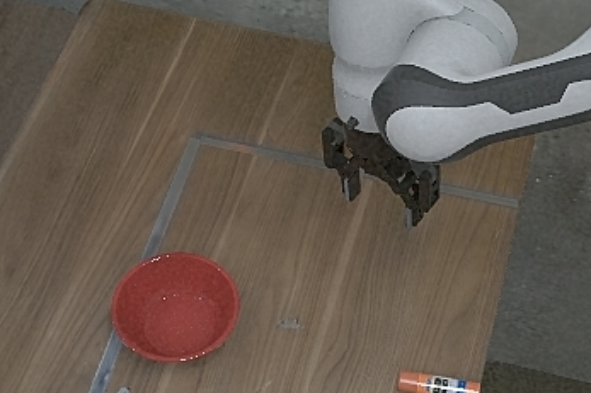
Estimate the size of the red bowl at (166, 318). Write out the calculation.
Physical size ~ 16.3 cm
Opposite edges: (110, 307), (239, 307)
Size in the image = 239 - 110 = 129 px
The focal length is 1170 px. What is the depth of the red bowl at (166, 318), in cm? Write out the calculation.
Depth = focal length * physical size / size in the image = 1170 * 16.3 / 129 = 147.8 cm
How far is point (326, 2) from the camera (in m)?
1.758
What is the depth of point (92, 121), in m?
1.718
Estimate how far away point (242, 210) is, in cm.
164.9
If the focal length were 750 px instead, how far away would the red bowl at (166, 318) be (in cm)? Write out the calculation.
Depth = focal length * physical size / size in the image = 750 * 16.3 / 129 = 94.8 cm
